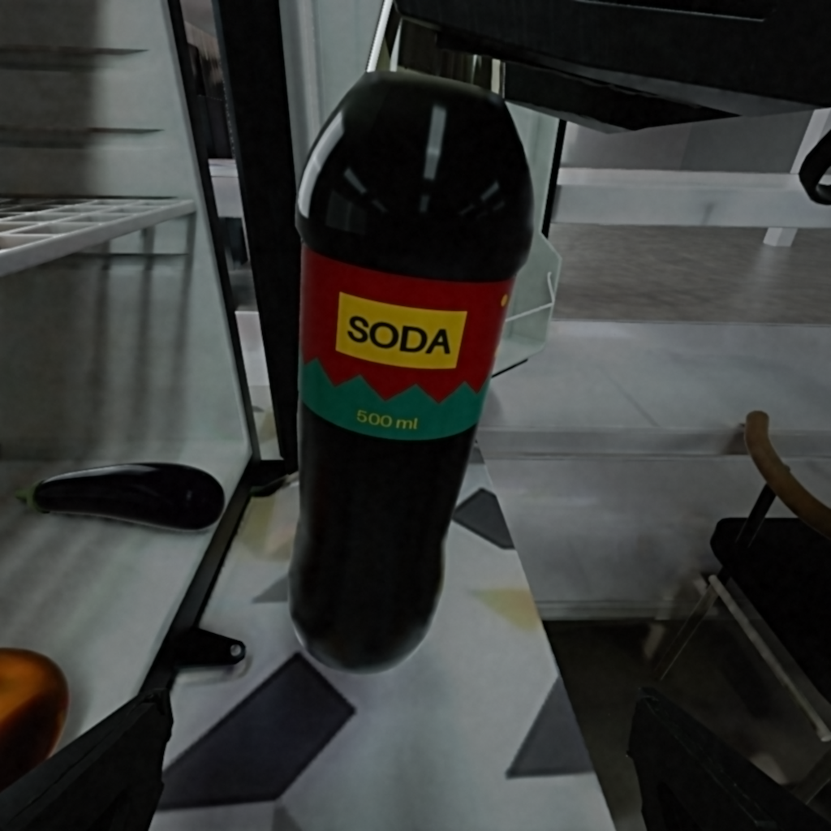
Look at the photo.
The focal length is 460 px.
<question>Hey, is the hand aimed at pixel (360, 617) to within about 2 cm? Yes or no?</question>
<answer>No.</answer>
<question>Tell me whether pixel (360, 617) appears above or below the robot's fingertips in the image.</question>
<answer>Above.</answer>
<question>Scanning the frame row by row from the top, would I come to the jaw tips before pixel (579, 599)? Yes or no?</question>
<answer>No.</answer>
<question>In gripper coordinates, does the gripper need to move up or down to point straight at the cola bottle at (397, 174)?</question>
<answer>up</answer>
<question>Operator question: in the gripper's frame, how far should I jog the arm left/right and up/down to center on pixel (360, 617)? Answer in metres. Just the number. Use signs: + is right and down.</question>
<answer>(-0.016, 0.035)</answer>
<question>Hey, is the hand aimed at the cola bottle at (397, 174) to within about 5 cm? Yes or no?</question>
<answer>No.</answer>
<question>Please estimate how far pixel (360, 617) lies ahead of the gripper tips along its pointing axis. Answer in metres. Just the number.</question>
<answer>0.063</answer>
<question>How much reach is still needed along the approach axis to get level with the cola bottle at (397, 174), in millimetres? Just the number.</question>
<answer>41</answer>
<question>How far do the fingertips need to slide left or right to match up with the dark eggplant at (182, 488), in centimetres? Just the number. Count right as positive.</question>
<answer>-16.0</answer>
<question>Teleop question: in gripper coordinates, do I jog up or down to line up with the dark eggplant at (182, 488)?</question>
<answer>down</answer>
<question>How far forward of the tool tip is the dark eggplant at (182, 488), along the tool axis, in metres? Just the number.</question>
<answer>0.221</answer>
